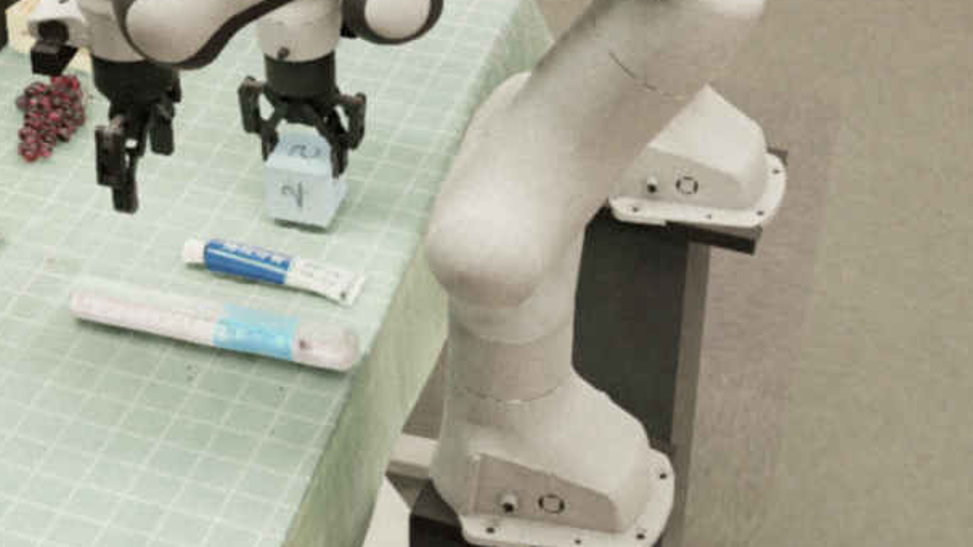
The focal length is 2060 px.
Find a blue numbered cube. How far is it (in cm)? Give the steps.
Location: (304, 159)
Edges: (297, 221), (312, 134)
Size in the image = √((312 - 297)² + (221 - 134)²) = 88 px
True size ≈ 9.6 cm
Distance from the camera = focal length · true size / size in the image = 2060 · 9.6 / 88 = 224.7 cm
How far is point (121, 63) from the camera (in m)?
1.79
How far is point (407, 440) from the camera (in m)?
3.00
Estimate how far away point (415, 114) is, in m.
2.43
